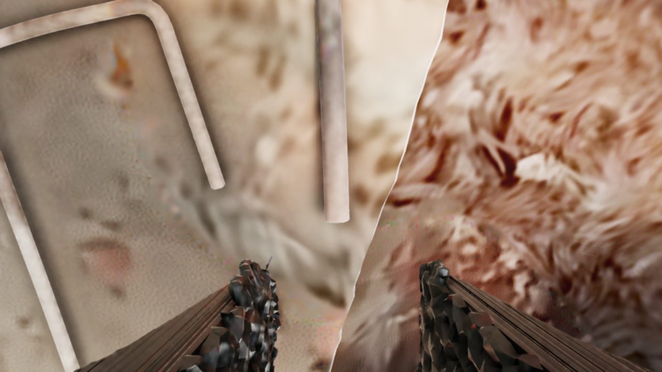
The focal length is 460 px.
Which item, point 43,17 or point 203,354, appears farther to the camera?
point 43,17

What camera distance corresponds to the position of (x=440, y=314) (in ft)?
0.21

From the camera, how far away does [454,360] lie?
0.192 ft

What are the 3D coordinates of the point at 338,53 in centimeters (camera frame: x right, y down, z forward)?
(0.2, -4.4, 15.2)

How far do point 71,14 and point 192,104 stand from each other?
0.04 m

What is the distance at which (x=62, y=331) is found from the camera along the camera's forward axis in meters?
0.18

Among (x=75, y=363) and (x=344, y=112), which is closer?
(x=344, y=112)

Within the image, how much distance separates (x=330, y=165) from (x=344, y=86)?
2.7 centimetres

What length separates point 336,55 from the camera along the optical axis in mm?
151

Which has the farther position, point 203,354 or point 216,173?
point 216,173

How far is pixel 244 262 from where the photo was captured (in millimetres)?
64

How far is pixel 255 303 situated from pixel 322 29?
0.363 ft

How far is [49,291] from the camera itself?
171 mm

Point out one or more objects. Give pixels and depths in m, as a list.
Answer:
- loose steel stirrup (172, 44): 0.149 m
- thin rod (332, 167): 0.156 m

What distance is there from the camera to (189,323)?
0.05 meters

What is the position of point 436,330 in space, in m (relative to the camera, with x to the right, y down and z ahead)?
(0.015, 0.020, 0.063)

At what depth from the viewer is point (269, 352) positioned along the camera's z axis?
74 mm

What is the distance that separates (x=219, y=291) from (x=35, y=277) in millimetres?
143
